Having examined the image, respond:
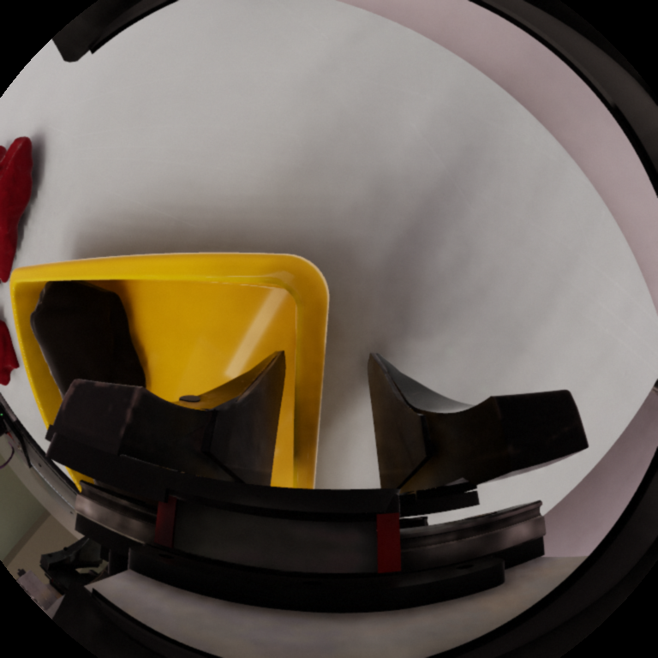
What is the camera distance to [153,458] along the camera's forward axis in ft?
0.123

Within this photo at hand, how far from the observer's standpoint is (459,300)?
6.23 inches

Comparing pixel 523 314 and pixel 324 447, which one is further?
pixel 324 447

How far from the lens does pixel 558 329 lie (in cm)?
15.7

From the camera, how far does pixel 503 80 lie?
104 millimetres

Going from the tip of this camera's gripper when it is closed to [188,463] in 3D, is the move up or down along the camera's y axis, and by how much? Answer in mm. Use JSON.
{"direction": "down", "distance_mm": 17}

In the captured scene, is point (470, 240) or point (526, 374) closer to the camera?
point (470, 240)

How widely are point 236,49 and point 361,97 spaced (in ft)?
0.339

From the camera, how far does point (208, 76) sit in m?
0.123

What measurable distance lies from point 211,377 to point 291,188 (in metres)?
0.137

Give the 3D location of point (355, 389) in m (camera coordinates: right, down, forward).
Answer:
(0.018, 0.040, 0.180)

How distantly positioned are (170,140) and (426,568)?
0.234 metres

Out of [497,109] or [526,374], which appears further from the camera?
[526,374]

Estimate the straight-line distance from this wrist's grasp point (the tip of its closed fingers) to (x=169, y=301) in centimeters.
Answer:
11.6

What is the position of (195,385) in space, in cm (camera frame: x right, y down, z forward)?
(-9.9, 4.2, 18.7)

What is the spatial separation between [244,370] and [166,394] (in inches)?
3.10

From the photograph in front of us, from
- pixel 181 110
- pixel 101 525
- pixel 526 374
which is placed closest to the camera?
pixel 101 525

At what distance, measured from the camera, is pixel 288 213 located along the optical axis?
0.151 m

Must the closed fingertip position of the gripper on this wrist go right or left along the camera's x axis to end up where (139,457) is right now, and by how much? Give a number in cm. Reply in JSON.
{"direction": "left", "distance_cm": 2.9}

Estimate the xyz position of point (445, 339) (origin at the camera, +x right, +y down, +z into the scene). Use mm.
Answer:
(75, 7, 166)

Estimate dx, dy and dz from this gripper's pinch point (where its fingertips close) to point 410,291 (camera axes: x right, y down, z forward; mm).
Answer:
(50, -34, 14)

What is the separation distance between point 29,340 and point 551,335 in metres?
0.408

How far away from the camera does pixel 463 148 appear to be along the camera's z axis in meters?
0.131

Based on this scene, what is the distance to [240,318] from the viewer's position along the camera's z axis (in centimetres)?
16.9

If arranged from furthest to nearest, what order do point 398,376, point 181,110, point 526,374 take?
point 526,374 > point 181,110 > point 398,376

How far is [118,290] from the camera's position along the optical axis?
6.70 inches

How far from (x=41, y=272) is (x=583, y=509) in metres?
0.622
